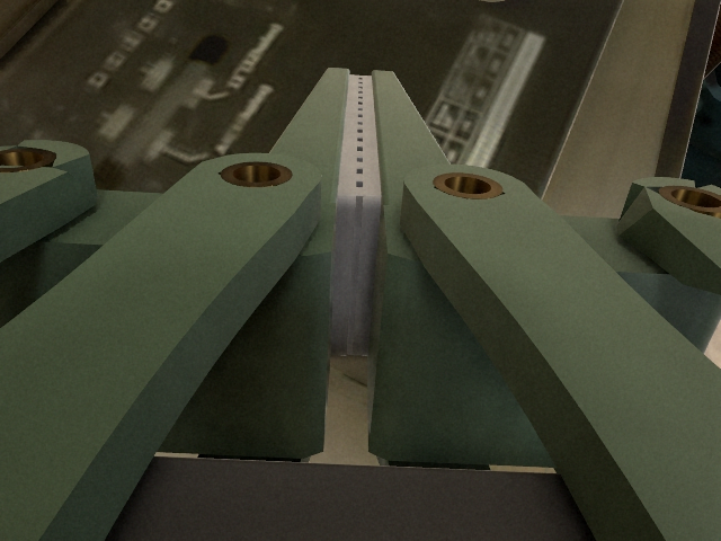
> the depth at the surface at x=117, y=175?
139 millimetres
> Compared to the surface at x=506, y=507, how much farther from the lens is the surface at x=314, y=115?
56 millimetres
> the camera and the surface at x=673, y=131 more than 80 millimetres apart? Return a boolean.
true
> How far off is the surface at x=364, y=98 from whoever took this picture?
96 millimetres
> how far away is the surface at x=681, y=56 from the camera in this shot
201 millimetres
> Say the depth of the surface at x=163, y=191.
138 millimetres
